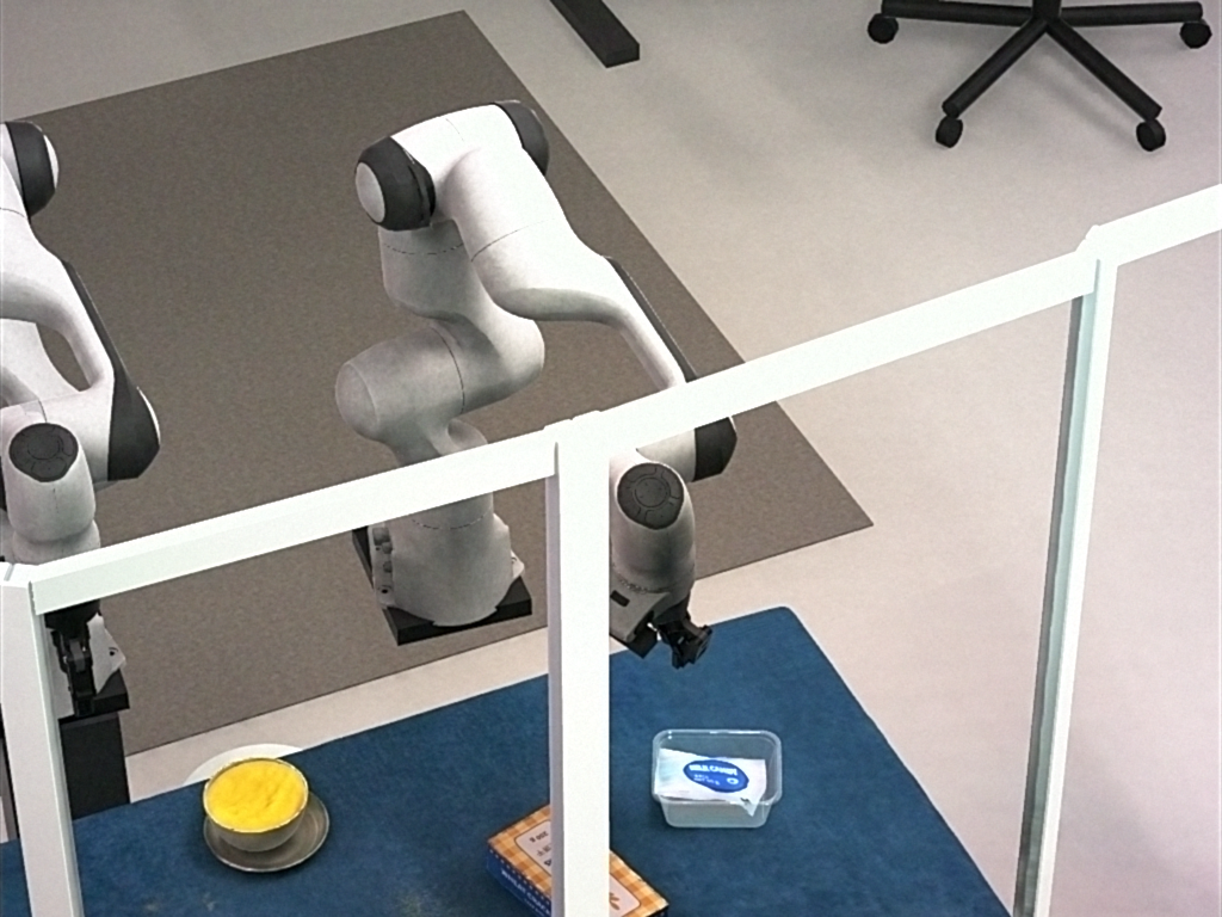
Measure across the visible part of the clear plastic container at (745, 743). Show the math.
Real size ≈ 14.7 cm
Edge pixels: (651, 778), (781, 778)
Size in pixels = 781 − 651 = 130 px
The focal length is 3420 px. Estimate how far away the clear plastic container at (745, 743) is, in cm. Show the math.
Distance from the camera = focal length × real size / size in pixels = 3420 × 14.7 / 130 = 386.7 cm
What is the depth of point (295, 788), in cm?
386.4
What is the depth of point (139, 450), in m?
3.512
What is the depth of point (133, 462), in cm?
351.7
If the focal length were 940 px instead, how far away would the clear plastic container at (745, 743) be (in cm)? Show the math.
Distance from the camera = focal length × real size / size in pixels = 940 × 14.7 / 130 = 106.3 cm
